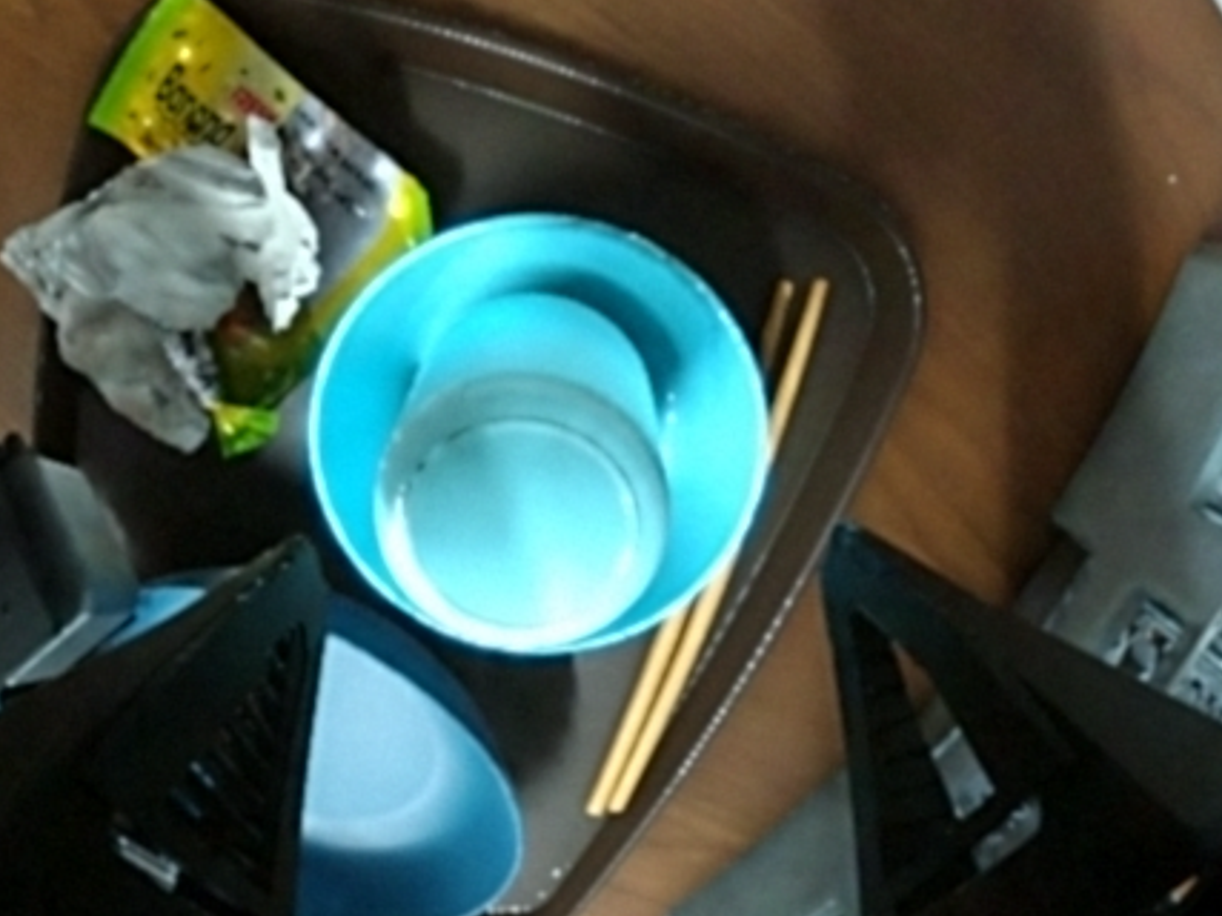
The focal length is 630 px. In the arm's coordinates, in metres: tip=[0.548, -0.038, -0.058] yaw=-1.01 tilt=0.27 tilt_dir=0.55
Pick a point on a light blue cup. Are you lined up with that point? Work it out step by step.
Light blue cup: at (522, 482)
Spot straight below the gripper: (566, 521)
Offset right in the picture ≈ -0.008 m
Offset up in the picture ≈ 0.008 m
Picture right, in the arm's axes = (cos(yaw), sin(yaw)) = (cos(-1.01), sin(-1.01)) = (0.532, -0.847)
Picture up, in the arm's axes = (-sin(yaw), cos(yaw)) = (0.847, 0.532)
Move = offset right · picture right + offset up · picture up = -0.008 · (0.532, -0.847) + 0.008 · (0.847, 0.532) = (0.003, 0.011) m
Target = tip + move = (0.548, -0.038) + (0.003, 0.011) = (0.551, -0.027) m
Length of the move = √(0.003² + 0.011²) = 0.011 m
Lined up (within 0.02 m)? 0.011 < 0.02, so yes
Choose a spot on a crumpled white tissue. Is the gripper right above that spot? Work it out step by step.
Crumpled white tissue: at (236, 210)
Spot straight below the gripper: (566, 521)
Offset right in the picture ≈ -0.087 m
Offset up in the picture ≈ 0.064 m
Picture right, in the arm's axes = (cos(yaw), sin(yaw)) = (cos(-1.01), sin(-1.01)) = (0.532, -0.847)
Picture up, in the arm's axes = (-sin(yaw), cos(yaw)) = (0.847, 0.532)
Move = offset right · picture right + offset up · picture up = -0.087 · (0.532, -0.847) + 0.064 · (0.847, 0.532) = (0.008, 0.108) m
Target = tip + move = (0.548, -0.038) + (0.008, 0.108) = (0.556, 0.070) m
Length of the move = √(0.008² + 0.108²) = 0.108 m
Lined up (within 0.02 m)? 0.108 ≥ 0.02, so no
